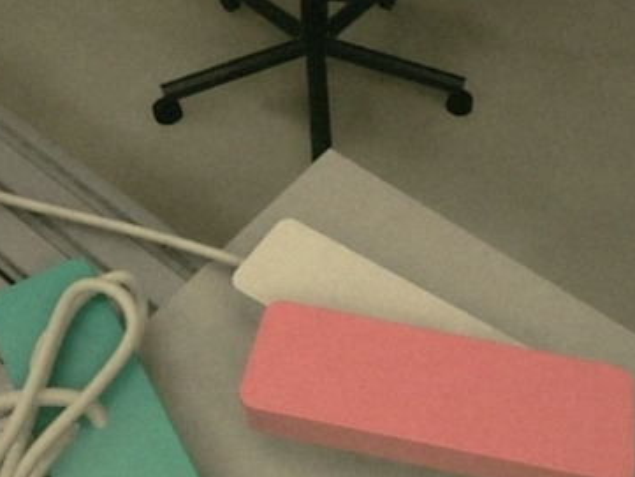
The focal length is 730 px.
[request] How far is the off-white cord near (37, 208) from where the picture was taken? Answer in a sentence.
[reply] The z-distance from the camera to the off-white cord near (37, 208) is 0.431 m.
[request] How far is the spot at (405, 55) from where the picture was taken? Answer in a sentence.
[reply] The z-distance from the camera to the spot at (405, 55) is 1.611 m.
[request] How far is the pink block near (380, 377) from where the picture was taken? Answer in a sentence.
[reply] The z-distance from the camera to the pink block near (380, 377) is 0.310 m.
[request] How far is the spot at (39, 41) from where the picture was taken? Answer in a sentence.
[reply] The z-distance from the camera to the spot at (39, 41) is 1.632 m.
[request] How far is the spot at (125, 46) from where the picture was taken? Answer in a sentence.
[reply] The z-distance from the camera to the spot at (125, 46) is 1.623 m.
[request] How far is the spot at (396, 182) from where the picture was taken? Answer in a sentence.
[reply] The z-distance from the camera to the spot at (396, 182) is 1.410 m.
